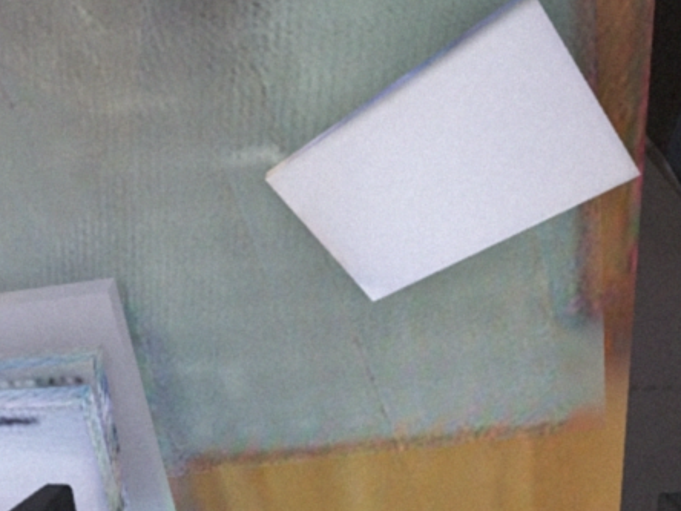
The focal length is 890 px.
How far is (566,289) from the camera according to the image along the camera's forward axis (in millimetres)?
152

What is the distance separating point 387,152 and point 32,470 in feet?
0.247

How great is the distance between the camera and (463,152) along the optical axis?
0.136 metres

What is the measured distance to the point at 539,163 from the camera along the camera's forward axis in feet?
0.449

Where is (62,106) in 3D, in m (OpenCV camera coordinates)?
(-0.043, -0.023, 0.137)

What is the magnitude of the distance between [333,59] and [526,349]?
62 millimetres

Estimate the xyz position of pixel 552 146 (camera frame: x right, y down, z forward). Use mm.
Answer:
(32, -17, 135)

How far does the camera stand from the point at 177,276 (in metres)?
0.151

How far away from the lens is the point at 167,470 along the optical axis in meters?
0.172

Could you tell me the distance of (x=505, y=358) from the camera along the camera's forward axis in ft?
0.521

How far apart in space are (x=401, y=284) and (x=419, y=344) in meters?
0.015

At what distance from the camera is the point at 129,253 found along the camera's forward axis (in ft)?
0.490

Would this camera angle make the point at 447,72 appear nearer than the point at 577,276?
Yes

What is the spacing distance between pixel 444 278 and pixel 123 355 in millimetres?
55

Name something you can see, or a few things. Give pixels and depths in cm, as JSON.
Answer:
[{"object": "small white rectangular card", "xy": [411, 210], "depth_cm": 14.1}]

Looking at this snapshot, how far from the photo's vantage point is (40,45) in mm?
132

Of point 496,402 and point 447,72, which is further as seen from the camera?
point 496,402
